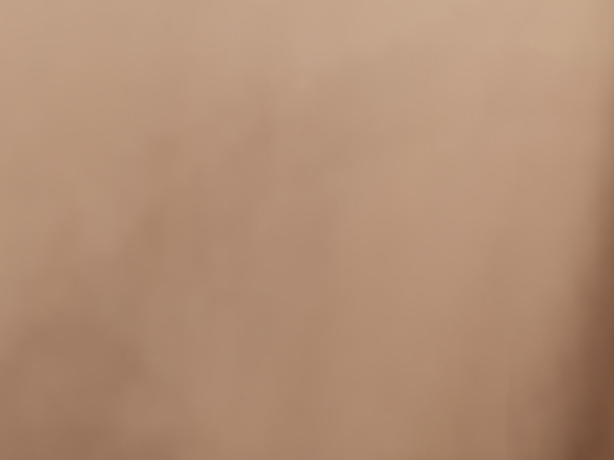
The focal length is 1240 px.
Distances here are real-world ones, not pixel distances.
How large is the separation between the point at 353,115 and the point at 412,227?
12mm

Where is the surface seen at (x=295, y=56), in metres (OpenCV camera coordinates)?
(-0.001, -0.013, 0.093)

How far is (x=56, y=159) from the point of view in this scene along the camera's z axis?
0.084 metres

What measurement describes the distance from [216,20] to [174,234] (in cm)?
1.6

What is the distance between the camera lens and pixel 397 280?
4.13 inches

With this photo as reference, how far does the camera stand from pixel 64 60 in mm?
82

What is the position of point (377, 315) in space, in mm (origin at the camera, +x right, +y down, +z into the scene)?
(6, 7, 105)

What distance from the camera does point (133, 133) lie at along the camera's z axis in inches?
3.42

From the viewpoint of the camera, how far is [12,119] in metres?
0.082

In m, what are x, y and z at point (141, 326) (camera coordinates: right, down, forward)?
(-0.012, 0.007, 0.092)

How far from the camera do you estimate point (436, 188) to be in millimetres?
104

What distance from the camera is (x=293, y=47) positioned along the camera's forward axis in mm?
92

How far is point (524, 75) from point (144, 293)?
38 millimetres

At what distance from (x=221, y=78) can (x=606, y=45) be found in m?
0.039

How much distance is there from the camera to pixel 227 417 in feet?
0.326

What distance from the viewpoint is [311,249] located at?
0.099 meters

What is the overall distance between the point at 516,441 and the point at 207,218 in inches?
1.70
